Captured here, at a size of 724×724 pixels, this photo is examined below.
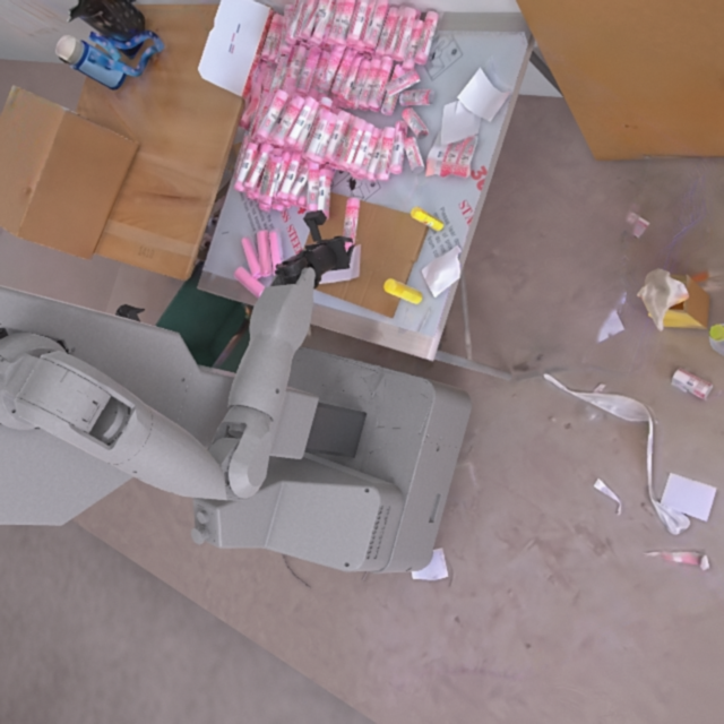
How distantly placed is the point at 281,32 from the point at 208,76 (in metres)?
0.224

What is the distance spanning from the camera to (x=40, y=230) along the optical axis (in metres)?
2.360

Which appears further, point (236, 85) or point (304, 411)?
point (236, 85)

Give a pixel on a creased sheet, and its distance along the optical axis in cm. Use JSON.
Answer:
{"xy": [463, 121], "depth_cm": 189.0}

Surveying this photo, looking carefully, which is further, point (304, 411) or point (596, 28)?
point (304, 411)

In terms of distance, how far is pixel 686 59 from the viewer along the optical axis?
5.627ft

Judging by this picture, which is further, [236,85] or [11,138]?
[11,138]

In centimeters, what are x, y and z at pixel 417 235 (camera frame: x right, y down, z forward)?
(12.6, -28.5, 191.4)

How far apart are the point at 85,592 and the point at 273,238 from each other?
5.579ft

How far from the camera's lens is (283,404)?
1888 mm

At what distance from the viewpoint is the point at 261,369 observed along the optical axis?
1.665 metres

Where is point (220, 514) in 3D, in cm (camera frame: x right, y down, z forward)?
(-31.4, 33.6, 187.2)

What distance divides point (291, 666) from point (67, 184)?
1.533m

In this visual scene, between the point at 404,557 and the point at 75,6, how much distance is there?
1.842m

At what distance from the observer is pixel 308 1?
209.8 centimetres

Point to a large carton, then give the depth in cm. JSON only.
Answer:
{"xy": [59, 206], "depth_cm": 237.6}

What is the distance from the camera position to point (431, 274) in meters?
1.871

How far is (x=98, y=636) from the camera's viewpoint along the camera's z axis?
3028mm

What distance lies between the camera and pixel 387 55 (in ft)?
6.614
